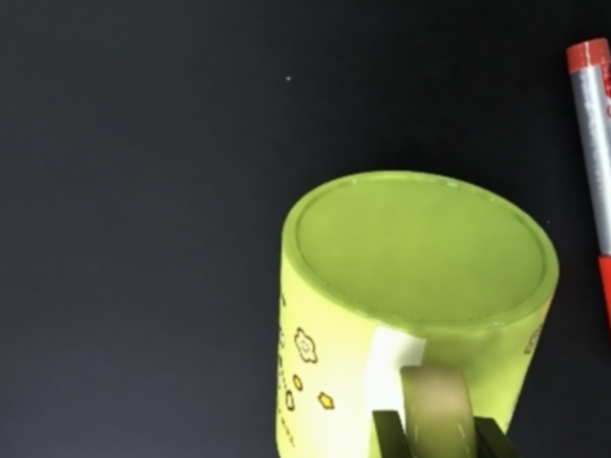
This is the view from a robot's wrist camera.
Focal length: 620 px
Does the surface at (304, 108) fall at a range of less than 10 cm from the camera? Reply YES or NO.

NO

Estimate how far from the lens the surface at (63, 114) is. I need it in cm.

27.5 cm

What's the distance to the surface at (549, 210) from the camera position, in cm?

27.3 cm

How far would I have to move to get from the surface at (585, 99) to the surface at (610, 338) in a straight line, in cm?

10.8 cm

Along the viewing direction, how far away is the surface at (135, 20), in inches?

10.7 in

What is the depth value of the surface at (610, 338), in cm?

27.6 cm

